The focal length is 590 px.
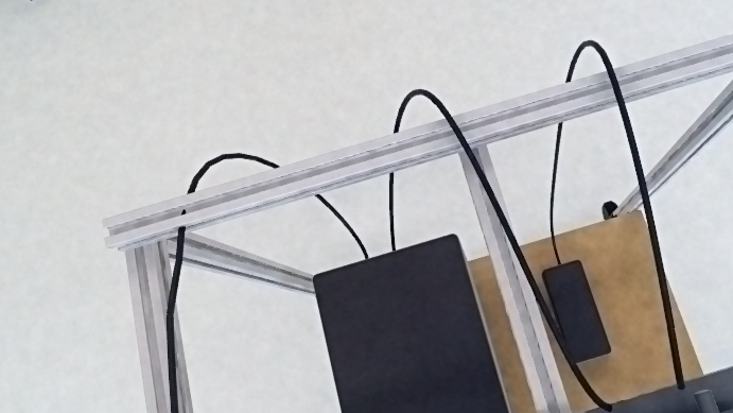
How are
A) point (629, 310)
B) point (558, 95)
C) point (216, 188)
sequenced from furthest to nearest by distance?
point (629, 310) → point (216, 188) → point (558, 95)

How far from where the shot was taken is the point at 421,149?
388 mm

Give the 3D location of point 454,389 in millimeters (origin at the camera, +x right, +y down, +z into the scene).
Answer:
(88, 179, 577)

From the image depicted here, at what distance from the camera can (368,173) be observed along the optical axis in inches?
16.09

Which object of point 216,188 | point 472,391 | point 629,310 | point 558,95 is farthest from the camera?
point 629,310

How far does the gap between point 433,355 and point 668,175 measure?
0.38 m

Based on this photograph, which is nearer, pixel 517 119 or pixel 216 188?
pixel 517 119

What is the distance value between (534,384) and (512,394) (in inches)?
20.52

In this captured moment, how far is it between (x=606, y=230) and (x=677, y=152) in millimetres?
263

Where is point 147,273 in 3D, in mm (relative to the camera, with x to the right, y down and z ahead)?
(-145, 45, 432)

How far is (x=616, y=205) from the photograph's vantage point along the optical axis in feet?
3.23

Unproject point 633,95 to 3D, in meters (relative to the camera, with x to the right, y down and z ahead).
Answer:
(0.184, -0.077, 0.380)

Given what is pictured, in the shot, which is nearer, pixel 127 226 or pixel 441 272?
pixel 127 226

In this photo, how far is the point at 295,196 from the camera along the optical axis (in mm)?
414

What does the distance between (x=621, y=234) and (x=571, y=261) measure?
0.330ft

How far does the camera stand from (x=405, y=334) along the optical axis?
0.60 metres

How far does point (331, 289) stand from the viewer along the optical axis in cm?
62.6

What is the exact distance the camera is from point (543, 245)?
0.88m

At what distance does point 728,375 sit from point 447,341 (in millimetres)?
305

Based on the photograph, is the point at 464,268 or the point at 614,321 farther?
the point at 614,321

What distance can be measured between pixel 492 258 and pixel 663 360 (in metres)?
0.58

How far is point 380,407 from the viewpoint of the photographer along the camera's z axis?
0.59m

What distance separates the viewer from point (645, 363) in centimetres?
80.9
